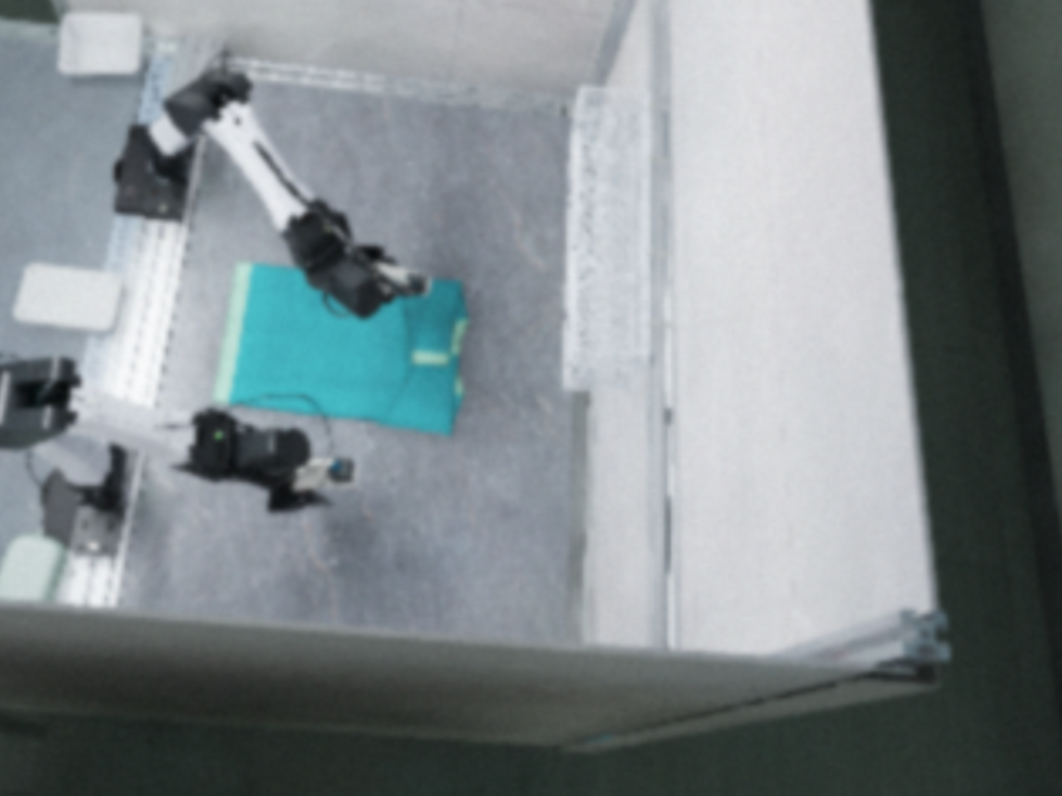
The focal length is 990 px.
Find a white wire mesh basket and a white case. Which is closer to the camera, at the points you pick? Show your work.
White wire mesh basket: at (645, 227), depth ≈ 135.8 cm
White case: at (52, 308), depth ≈ 164.3 cm
Compare the depths: 135.8 < 164.3
Closer to the camera: white wire mesh basket
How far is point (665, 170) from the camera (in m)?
1.375
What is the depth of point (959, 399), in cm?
262.9
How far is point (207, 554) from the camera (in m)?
1.552
